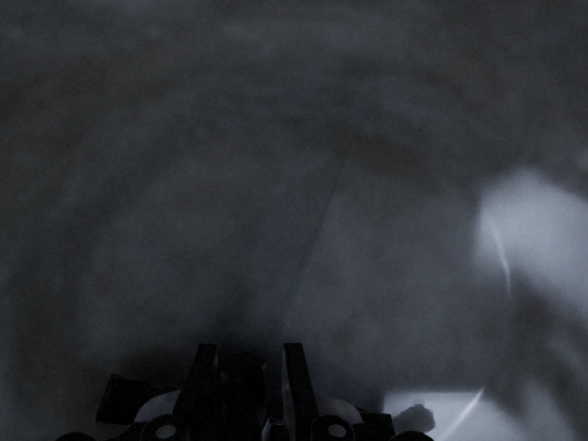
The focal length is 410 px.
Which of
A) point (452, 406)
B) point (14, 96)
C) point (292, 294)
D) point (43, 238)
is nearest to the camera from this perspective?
point (14, 96)

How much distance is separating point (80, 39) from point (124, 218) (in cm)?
7.2

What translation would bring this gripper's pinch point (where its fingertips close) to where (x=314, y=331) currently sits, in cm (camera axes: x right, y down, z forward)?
(2.4, -1.2, 0.5)

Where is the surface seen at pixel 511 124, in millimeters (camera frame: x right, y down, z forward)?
(61, -27, 121)

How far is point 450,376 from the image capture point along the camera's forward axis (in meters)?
0.17

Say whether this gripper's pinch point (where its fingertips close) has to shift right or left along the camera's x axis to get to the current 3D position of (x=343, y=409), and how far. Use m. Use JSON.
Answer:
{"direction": "right", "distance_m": 0.031}

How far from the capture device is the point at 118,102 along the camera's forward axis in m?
0.11

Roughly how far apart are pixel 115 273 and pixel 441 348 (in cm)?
12.8

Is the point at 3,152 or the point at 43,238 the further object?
the point at 43,238

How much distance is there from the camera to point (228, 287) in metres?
0.15

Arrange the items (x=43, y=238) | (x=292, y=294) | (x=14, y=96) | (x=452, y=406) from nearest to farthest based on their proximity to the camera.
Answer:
(x=14, y=96), (x=43, y=238), (x=292, y=294), (x=452, y=406)

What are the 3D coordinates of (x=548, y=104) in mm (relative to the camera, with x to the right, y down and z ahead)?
(61, -28, 104)

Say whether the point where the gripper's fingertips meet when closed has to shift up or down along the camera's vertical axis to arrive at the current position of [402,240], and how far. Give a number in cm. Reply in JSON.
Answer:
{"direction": "up", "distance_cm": 4.7}

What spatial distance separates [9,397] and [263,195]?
0.11 m

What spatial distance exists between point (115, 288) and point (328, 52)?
0.11 m

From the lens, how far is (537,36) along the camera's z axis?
0.09m

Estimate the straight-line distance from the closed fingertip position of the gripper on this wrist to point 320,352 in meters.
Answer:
0.03

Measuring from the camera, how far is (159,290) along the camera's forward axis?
0.15 m

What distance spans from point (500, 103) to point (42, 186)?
0.13 m

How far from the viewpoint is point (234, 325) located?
15.4 cm

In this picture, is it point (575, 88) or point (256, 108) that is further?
point (256, 108)

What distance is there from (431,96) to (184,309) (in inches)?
4.37

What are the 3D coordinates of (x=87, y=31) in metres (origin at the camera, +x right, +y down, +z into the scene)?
(-0.040, -0.037, 0.076)

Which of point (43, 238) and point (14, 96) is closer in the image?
point (14, 96)

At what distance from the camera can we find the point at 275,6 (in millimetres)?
86

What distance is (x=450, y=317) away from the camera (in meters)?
0.16

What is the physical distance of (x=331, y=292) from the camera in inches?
6.05
